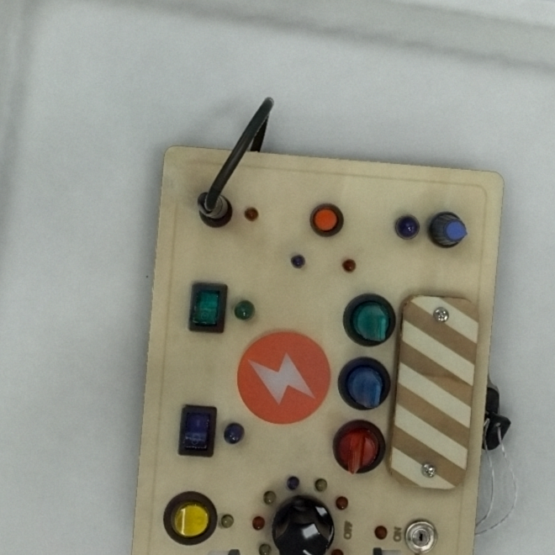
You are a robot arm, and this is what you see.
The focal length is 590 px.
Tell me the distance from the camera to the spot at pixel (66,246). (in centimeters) 30.0 centimeters
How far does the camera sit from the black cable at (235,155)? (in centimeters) 21.5 centimeters
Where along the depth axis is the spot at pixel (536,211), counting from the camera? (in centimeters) 28.2 centimeters
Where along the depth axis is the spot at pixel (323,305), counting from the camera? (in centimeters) 26.3 centimeters
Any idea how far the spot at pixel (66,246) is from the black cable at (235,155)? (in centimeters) 12.5 centimeters
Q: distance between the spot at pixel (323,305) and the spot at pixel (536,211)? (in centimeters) 11.8 centimeters
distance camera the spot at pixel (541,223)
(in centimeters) 28.2 centimeters
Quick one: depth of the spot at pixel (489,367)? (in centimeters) 29.2 centimeters
